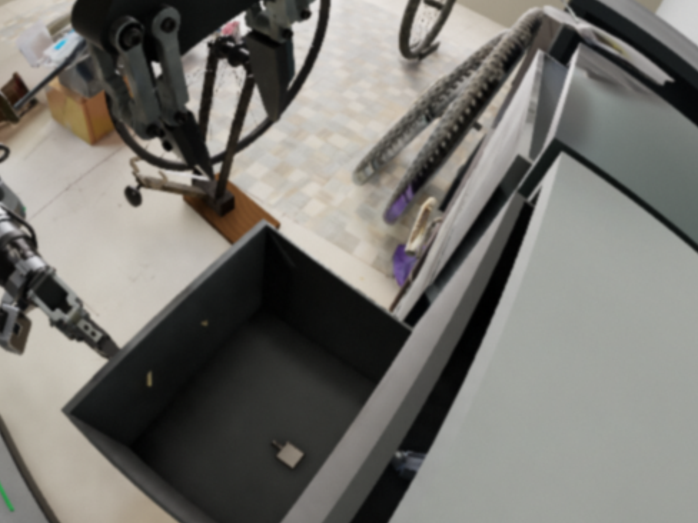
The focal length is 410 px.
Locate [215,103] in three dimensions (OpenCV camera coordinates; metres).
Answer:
(-0.507, -0.587, 1.399)

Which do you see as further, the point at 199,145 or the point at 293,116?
the point at 293,116

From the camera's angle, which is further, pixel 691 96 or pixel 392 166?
pixel 392 166

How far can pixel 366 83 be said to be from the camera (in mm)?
1684

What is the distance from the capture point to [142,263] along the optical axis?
97.7 cm

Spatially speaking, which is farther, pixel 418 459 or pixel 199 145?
pixel 418 459

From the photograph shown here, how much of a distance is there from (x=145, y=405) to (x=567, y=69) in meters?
0.643

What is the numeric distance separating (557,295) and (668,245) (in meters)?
0.120

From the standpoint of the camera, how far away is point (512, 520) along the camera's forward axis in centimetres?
9.9

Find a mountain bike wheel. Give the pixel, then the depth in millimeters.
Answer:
(472, 100), 684 millimeters

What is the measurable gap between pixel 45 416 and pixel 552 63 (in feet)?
3.788

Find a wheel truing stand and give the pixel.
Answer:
(238, 217)

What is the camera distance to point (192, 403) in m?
0.463

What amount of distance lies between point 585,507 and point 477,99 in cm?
71.0

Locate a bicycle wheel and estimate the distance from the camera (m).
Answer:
(323, 25), 0.959 m

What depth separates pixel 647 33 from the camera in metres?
0.501

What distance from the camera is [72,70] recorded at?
95.0 centimetres

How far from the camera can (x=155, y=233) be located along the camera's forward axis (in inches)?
40.79

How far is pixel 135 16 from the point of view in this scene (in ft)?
0.312

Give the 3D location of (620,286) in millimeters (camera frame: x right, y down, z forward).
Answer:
(129, 14, 165)
